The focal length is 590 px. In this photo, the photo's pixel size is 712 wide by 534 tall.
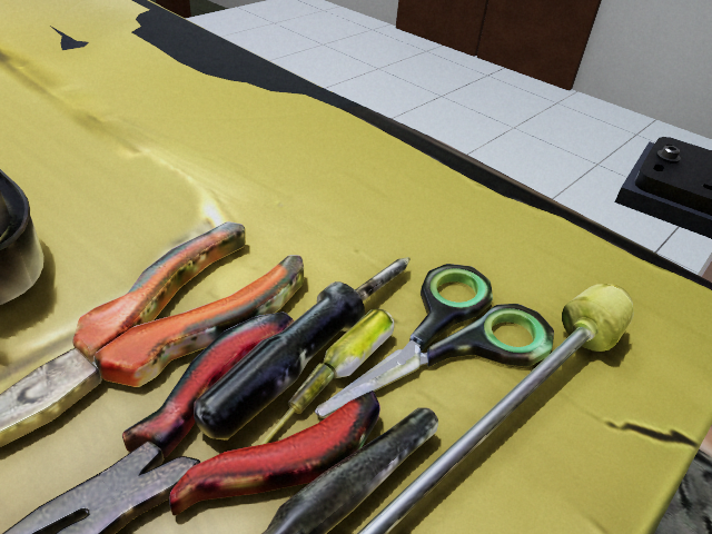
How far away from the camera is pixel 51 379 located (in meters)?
0.23

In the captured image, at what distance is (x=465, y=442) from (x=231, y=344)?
106 mm

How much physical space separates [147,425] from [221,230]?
12.0 centimetres

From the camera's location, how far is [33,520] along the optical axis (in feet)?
0.64

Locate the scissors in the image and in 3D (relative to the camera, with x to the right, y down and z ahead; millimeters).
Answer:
[474,334], at (56, 32, 278)

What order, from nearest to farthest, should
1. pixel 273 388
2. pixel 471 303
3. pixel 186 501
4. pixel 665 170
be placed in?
pixel 186 501 → pixel 273 388 → pixel 471 303 → pixel 665 170

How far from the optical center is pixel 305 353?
250mm

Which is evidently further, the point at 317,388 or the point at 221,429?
the point at 317,388

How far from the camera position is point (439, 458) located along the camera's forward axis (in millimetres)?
220

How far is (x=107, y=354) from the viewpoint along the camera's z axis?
0.798ft

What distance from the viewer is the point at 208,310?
26.6 cm

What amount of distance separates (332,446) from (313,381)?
0.03 meters

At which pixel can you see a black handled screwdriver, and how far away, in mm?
(253, 369), 233 mm

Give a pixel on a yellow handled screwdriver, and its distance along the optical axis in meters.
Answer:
(375,319), 0.269 meters

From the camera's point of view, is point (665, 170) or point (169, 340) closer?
point (169, 340)

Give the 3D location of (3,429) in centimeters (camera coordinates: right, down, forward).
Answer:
(-13.0, 6.0, 21.7)

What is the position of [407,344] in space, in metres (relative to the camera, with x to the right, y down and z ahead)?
(0.024, 0.036, 0.273)

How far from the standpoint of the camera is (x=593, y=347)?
280 millimetres

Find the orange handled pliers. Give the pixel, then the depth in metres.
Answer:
(105, 353), 0.243 metres

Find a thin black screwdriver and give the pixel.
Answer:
[379, 458]

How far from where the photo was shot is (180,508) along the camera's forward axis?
0.21m

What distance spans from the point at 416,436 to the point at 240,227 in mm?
150
